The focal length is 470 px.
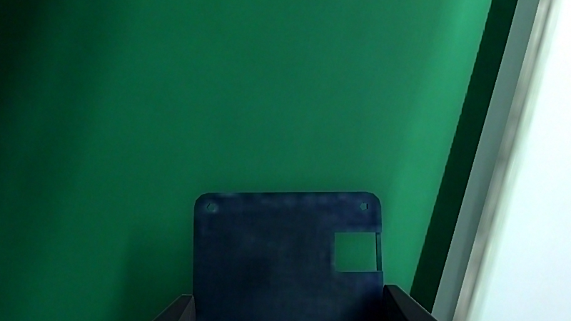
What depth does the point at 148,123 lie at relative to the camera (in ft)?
0.51

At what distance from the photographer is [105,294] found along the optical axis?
150 millimetres

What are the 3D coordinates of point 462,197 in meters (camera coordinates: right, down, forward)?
(0.057, 0.012, 0.152)

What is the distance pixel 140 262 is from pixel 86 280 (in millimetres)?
18

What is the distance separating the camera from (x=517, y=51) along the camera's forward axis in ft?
0.47

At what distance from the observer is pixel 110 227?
15.1 centimetres

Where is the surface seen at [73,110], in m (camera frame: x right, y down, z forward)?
(-0.070, -0.016, 0.154)

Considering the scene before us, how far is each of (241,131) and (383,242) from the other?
5.8 cm

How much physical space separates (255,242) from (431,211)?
0.218 feet

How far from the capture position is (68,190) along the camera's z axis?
0.15 m

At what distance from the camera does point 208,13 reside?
156mm

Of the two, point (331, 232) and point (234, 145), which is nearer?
point (331, 232)

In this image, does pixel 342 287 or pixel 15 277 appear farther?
pixel 15 277

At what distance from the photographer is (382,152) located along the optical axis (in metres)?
0.15

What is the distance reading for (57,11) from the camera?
0.16m

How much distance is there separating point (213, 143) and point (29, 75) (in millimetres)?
66

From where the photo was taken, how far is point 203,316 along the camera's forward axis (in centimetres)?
11.2

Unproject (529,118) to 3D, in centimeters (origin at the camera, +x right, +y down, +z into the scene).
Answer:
(7.0, -1.2, 13.4)

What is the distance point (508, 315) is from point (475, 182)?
0.127ft

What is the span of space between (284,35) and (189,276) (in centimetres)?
8.4
